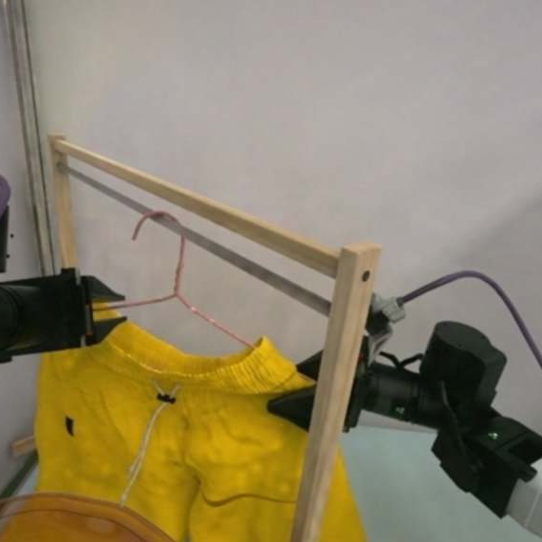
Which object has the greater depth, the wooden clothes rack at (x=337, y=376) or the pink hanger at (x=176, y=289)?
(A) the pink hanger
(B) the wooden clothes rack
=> (A) the pink hanger
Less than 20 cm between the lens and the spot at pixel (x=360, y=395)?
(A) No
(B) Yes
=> (A) No
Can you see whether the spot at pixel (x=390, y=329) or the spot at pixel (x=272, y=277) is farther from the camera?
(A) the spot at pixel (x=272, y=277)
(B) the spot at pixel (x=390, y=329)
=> (B) the spot at pixel (x=390, y=329)
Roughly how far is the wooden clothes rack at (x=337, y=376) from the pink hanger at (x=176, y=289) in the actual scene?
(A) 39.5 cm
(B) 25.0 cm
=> (B) 25.0 cm
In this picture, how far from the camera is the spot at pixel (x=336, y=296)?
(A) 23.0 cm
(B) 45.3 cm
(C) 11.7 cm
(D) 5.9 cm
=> (A) 23.0 cm
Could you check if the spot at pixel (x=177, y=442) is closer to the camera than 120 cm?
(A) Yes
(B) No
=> (A) Yes
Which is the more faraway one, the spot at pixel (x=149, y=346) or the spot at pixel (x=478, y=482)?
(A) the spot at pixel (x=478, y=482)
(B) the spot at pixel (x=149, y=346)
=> (B) the spot at pixel (x=149, y=346)
